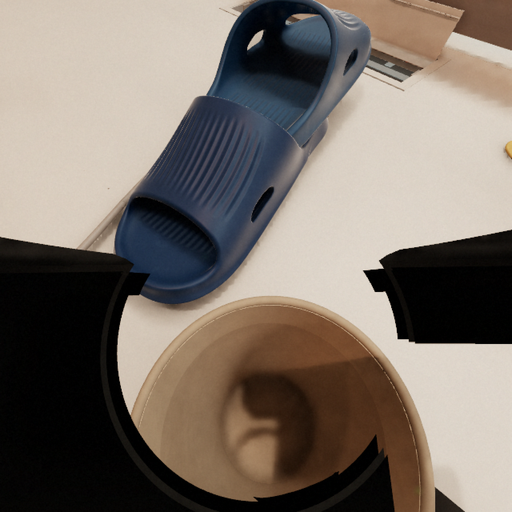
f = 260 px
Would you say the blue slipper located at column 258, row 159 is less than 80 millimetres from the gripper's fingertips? Nope
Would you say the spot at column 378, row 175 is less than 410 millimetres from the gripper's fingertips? Yep
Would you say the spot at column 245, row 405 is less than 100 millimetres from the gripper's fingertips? Yep
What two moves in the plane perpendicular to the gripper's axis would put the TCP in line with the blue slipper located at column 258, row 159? Left by 2 millimetres and up by 129 millimetres
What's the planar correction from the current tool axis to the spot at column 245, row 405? Left by 11 millimetres and down by 25 millimetres
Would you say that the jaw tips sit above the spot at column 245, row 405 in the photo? Nope
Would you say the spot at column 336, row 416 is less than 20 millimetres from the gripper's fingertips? Nope
